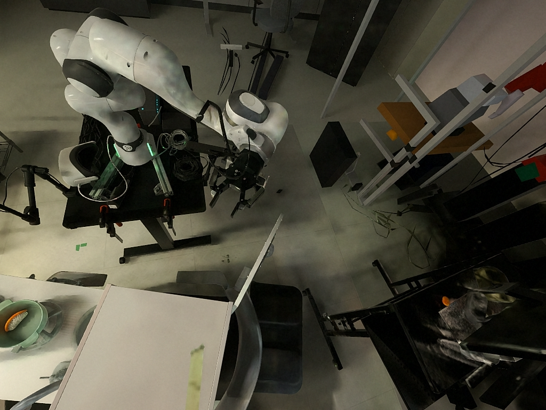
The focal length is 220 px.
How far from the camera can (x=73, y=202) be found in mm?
1028

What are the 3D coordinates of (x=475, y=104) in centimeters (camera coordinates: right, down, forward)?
(110.9, -55.1, 123.0)

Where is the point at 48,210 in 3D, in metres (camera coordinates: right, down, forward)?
(-1.700, 0.038, 1.698)

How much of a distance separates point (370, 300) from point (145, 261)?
177.4 cm

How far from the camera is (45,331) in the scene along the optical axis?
672 millimetres

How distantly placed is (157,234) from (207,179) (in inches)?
22.32

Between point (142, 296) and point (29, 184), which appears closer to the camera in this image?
point (142, 296)

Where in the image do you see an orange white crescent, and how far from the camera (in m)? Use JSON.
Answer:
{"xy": [14, 317], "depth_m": 0.644}

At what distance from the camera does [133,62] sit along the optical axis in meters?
0.506

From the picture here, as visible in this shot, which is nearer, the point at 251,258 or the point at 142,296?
the point at 142,296

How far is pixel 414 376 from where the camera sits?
35.91 inches

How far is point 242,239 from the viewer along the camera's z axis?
6.119 feet

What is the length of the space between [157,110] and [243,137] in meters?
1.010

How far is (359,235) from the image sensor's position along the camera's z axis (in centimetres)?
208.6

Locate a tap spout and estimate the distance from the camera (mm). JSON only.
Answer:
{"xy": [30, 399], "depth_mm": 507}

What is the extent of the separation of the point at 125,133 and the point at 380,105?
1.905m

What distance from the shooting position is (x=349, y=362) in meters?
1.577

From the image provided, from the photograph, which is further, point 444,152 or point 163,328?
point 444,152

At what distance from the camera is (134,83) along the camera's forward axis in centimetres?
85.5
